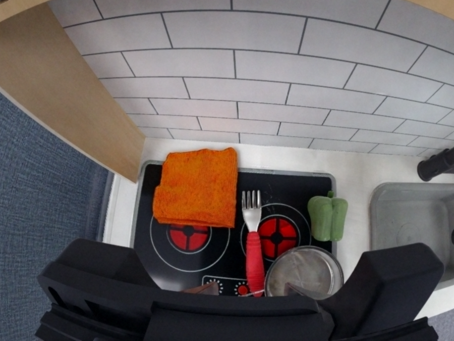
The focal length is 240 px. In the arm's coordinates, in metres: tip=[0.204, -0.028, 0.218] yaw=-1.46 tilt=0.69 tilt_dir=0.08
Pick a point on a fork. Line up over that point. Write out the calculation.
Fork: at (254, 243)
Where the gripper would land: (249, 266)
Gap right in the picture ≈ 0.006 m
Gap up in the picture ≈ 0.029 m
Picture right, in the arm's axes = (cos(yaw), sin(yaw)) = (cos(-1.46), sin(-1.46)) = (0.111, -0.994)
Picture up, in the arm's axes = (-sin(yaw), cos(yaw)) = (0.994, 0.111)
Move = gap right × picture right + gap up × picture up = 0.006 × (0.111, -0.994) + 0.029 × (0.994, 0.111) = (0.029, -0.003) m
Goal = tip + move = (0.204, -0.028) + (0.029, -0.003) = (0.233, -0.031) m
Length of the move = √(0.029² + (-0.003)²) = 0.029 m
Lined up to begin with (within 0.02 m)? 0.029 ≥ 0.02, so no
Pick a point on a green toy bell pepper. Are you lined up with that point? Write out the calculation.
Green toy bell pepper: at (327, 217)
Where the gripper would land: (249, 266)
Gap right in the picture ≈ 0.090 m
Gap up in the picture ≈ 0.056 m
Picture right, in the arm's axes = (cos(yaw), sin(yaw)) = (cos(-1.46), sin(-1.46)) = (0.111, -0.994)
Picture up, in the arm's axes = (-sin(yaw), cos(yaw)) = (0.994, 0.111)
Move = gap right × picture right + gap up × picture up = 0.090 × (0.111, -0.994) + 0.056 × (0.994, 0.111) = (0.066, -0.083) m
Goal = tip + move = (0.204, -0.028) + (0.066, -0.083) = (0.270, -0.111) m
Length of the move = √(0.066² + (-0.083)²) = 0.106 m
Lined up (within 0.02 m)? 0.106 ≥ 0.02, so no
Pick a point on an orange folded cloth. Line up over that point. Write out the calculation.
Orange folded cloth: at (208, 190)
Where the gripper would land: (249, 266)
Gap right in the picture ≈ -0.054 m
Gap up in the picture ≈ 0.096 m
Picture right, in the arm's axes = (cos(yaw), sin(yaw)) = (cos(-1.46), sin(-1.46)) = (0.111, -0.994)
Picture up, in the arm's axes = (-sin(yaw), cos(yaw)) = (0.994, 0.111)
Move = gap right × picture right + gap up × picture up = -0.054 × (0.111, -0.994) + 0.096 × (0.994, 0.111) = (0.089, 0.064) m
Goal = tip + move = (0.204, -0.028) + (0.089, 0.064) = (0.293, 0.036) m
Length of the move = √(0.089² + 0.064²) = 0.110 m
Lined up to begin with (within 0.02 m)? 0.110 ≥ 0.02, so no
